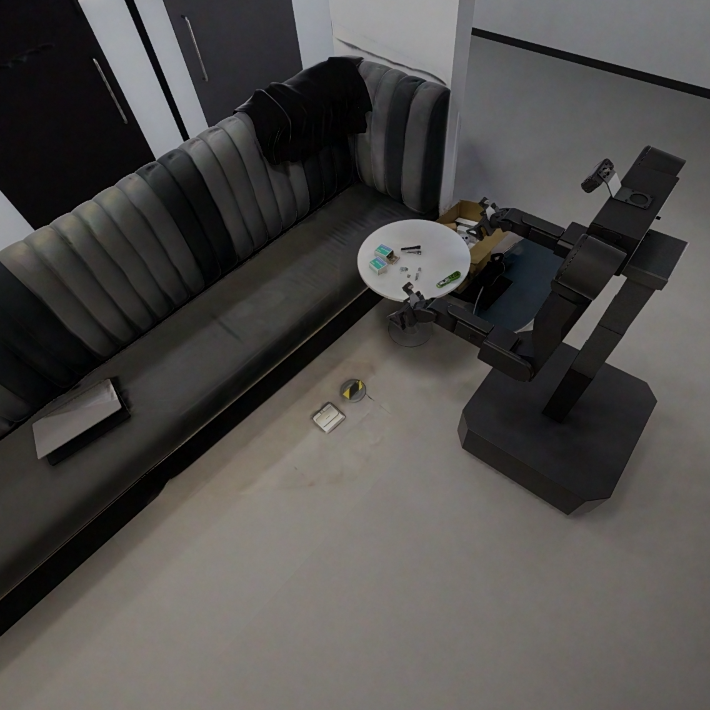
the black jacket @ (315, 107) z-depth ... 1.96 metres.
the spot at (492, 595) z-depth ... 1.68 metres.
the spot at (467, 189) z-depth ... 3.03 metres.
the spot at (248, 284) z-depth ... 2.08 metres.
